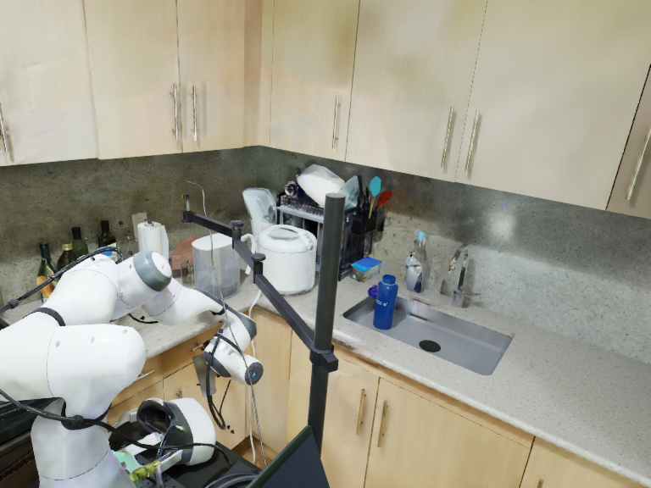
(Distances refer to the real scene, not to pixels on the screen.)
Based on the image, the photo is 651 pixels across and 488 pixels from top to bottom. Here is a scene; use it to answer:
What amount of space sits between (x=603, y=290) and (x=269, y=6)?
171.4cm

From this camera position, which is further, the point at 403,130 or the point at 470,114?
the point at 403,130

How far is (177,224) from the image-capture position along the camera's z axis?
2.13 m

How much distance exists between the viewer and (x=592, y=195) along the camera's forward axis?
1285 mm

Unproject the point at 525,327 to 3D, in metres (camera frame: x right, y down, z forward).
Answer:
(0.818, 0.341, 1.774)

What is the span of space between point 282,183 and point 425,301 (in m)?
1.02

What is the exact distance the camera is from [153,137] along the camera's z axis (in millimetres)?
1567

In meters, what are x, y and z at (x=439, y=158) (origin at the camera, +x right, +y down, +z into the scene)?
(0.400, -0.302, 1.527)

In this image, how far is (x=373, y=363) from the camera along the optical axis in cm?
154.3

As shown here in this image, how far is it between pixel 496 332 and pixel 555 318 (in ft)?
0.77

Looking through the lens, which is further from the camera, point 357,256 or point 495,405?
point 357,256

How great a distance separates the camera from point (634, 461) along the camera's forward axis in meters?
1.15

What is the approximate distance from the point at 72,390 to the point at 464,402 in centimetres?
109.1

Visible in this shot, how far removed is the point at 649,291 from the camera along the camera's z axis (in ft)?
5.03

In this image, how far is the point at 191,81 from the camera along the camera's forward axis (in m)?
1.63

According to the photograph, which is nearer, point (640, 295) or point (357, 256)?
point (640, 295)

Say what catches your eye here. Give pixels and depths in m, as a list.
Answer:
- cabinet door (136,125): 1.504 m

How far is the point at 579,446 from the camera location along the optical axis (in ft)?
3.88
